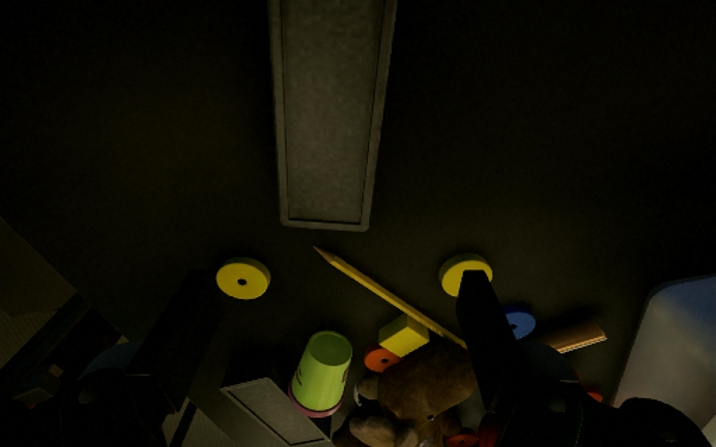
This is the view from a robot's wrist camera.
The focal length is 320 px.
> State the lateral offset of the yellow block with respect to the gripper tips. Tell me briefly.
For the yellow block: 1.8 inches to the right.
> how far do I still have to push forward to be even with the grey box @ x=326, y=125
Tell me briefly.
The grey box @ x=326, y=125: 2.2 inches.
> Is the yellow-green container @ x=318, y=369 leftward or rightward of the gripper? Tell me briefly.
Left.
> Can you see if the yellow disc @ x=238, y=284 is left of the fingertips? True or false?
true
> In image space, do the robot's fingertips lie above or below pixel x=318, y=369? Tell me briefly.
In the picture, the robot's fingertips are above pixel x=318, y=369.
